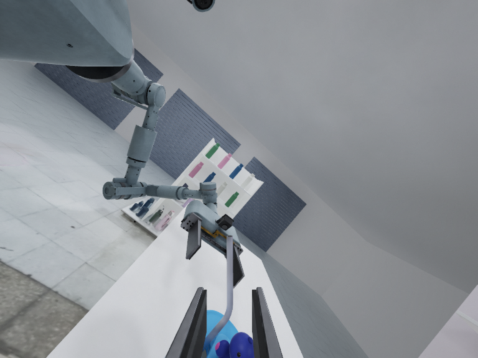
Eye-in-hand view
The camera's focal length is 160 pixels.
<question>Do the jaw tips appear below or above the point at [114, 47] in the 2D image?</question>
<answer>Below.</answer>
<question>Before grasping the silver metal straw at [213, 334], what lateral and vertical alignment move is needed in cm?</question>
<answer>Left by 1.8 cm; down by 5.3 cm.</answer>
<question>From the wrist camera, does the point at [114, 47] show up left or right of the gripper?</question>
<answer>Left.</answer>
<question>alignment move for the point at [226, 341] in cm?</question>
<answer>Left by 0.5 cm; down by 4.9 cm.</answer>
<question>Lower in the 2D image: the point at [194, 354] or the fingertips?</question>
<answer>The point at [194, 354].</answer>
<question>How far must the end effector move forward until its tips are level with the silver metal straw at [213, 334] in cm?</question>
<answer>3.9 cm.</answer>
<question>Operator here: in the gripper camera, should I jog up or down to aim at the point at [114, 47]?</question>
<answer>Up.</answer>
